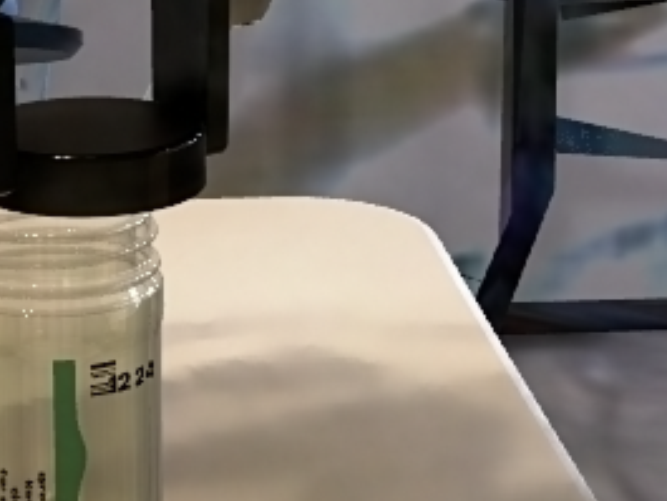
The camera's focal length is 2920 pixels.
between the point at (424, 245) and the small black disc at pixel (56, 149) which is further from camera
point at (424, 245)
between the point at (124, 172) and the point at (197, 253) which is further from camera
point at (197, 253)
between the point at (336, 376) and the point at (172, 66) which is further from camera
point at (336, 376)
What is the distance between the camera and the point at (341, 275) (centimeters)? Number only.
92
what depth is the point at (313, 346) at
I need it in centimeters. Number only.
85
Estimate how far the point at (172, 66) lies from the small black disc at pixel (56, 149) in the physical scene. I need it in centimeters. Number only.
4
